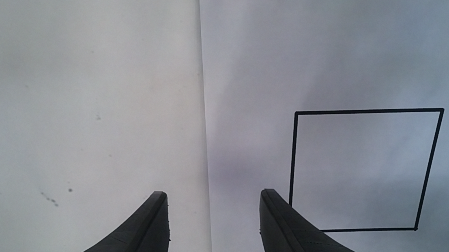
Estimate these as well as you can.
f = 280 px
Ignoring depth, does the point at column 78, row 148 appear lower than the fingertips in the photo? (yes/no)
no
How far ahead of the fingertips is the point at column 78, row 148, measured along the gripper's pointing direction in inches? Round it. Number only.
2
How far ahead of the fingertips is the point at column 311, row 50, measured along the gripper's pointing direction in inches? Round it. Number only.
2
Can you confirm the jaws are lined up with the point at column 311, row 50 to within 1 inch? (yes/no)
no
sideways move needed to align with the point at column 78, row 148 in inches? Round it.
3 left
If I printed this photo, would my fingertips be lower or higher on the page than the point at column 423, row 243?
higher
